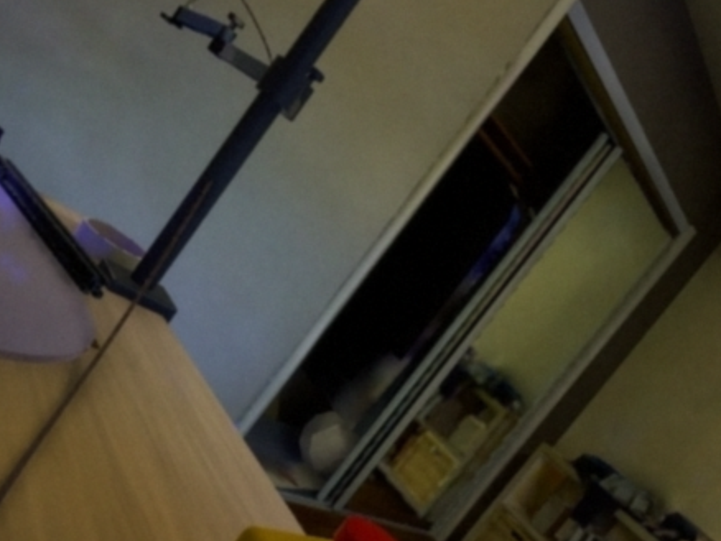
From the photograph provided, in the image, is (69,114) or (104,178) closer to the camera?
(69,114)

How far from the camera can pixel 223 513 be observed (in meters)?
0.393

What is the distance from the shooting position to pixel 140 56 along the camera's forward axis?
1.477 m

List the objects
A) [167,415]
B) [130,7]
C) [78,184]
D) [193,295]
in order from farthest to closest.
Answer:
[193,295]
[78,184]
[130,7]
[167,415]

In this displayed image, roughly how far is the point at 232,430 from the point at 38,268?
219 mm

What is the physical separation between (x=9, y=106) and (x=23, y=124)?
0.150 ft

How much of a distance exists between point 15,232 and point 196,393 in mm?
231

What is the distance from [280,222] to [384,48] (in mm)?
570

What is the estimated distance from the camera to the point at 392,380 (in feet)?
8.919

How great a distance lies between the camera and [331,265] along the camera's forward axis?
205.2cm

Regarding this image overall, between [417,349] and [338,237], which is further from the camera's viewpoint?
[417,349]

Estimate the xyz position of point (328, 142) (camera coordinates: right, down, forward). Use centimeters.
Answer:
(-9.2, -36.7, 184.5)

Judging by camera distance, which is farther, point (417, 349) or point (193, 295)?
point (417, 349)

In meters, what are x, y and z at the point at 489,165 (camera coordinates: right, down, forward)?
(0.542, -0.436, 2.676)

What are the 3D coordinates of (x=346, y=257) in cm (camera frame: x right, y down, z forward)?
(-4.5, -4.0, 207.1)

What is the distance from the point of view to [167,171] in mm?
1624

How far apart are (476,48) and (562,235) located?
3.286 ft

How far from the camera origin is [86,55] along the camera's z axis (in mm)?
1416

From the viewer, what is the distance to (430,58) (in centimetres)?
191.1

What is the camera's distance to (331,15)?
2.142 feet

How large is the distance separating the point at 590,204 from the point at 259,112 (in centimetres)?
229.1

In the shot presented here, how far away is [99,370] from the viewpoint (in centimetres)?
46.0

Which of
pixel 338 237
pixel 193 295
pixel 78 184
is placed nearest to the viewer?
pixel 78 184
